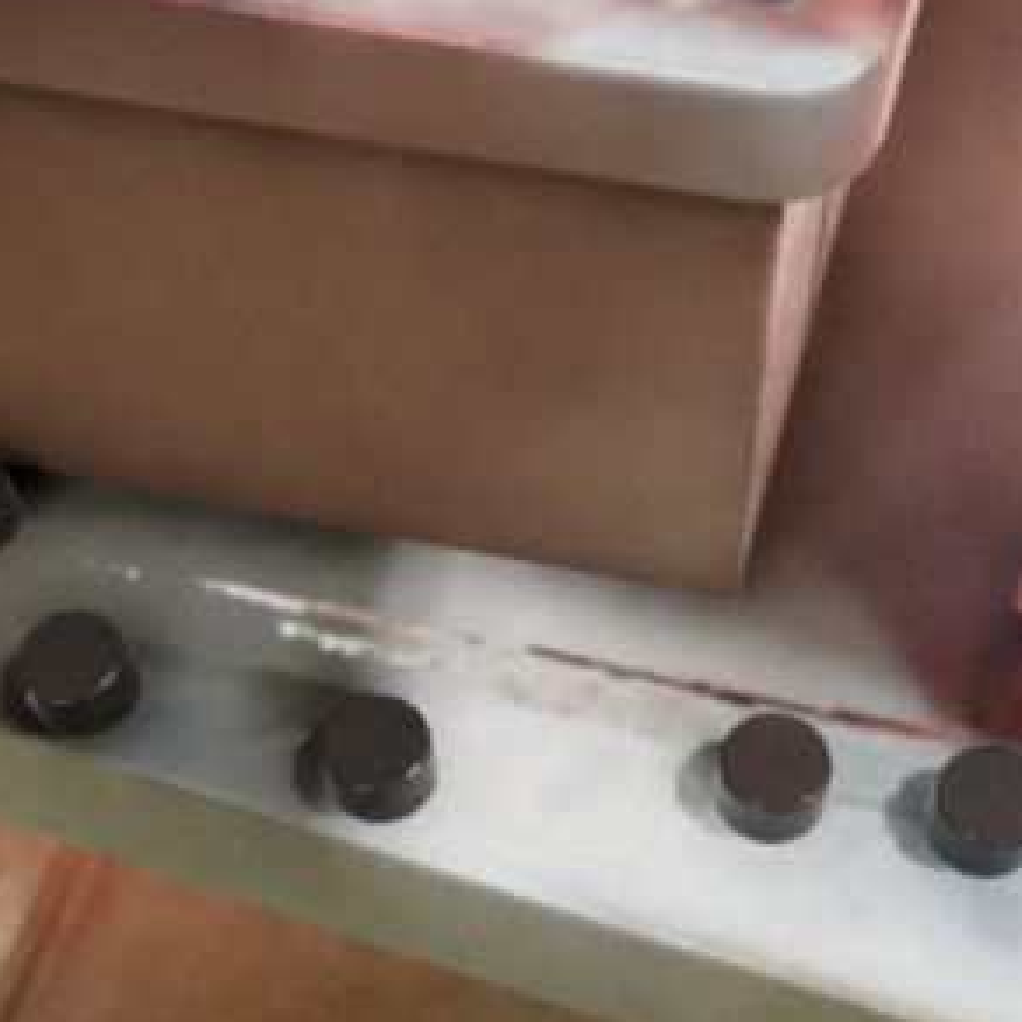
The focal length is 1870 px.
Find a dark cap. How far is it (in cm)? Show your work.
Pixel: (768, 764)
Edge pixels: (761, 843), (783, 714)
Apparent size = sqrt((783 - 761)^2 + (843 - 714)^2) = 131 px
Physical size: about 1.9 cm
Depth = focal length * physical size / apparent size = 1870 * 1.9 / 131 = 27.1 cm
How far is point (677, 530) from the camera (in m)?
0.286
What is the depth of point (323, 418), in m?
0.282
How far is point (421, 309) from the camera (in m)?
0.253
